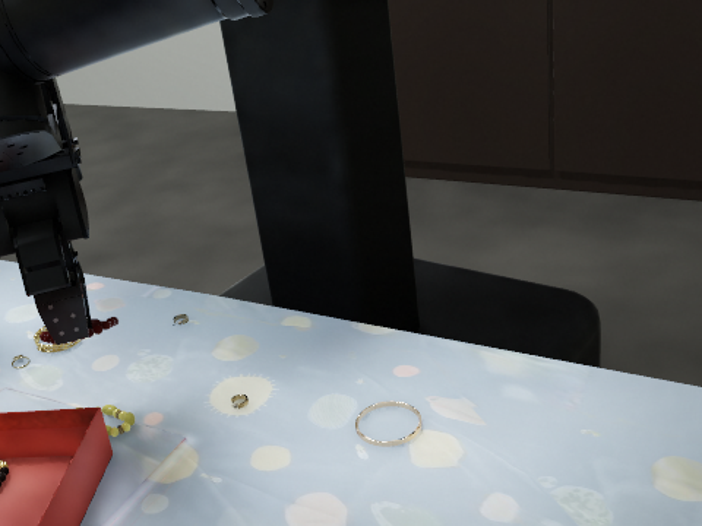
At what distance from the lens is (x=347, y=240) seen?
1071 mm

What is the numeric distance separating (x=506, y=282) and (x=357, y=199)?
0.37 metres

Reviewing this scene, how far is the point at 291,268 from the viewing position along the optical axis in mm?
1149

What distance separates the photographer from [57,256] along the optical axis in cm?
64.2

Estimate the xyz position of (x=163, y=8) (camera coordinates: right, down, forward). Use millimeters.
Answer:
(-108, -146, 493)

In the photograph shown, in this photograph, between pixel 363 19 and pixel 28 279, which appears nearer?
pixel 28 279

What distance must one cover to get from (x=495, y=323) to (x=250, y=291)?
408 millimetres

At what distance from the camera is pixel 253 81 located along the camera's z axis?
3.410ft

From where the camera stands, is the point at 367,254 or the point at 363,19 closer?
the point at 363,19

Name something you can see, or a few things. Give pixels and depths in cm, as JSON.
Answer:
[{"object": "yellow-green bead bracelet", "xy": [127, 417], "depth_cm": 80.1}]

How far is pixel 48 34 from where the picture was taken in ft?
1.65

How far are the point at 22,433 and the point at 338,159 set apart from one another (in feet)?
1.53

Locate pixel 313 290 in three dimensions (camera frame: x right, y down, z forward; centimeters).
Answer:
(-4.9, 3.6, 114.3)

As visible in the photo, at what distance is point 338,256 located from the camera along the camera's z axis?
42.81 inches

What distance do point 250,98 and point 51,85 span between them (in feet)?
1.46

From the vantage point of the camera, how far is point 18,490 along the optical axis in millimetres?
739

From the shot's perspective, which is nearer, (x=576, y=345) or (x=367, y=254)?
(x=367, y=254)

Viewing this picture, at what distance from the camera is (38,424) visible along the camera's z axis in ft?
2.49
